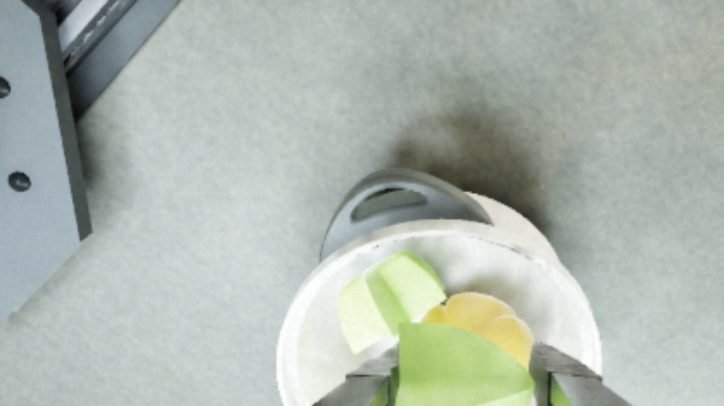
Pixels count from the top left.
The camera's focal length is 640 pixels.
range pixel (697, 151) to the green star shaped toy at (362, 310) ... 15.3 cm
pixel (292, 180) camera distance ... 27.5 cm
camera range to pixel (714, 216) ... 25.8 cm
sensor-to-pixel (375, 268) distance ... 26.2 cm
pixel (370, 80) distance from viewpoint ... 25.4 cm
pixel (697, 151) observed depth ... 24.8 cm
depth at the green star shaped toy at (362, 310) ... 26.3 cm
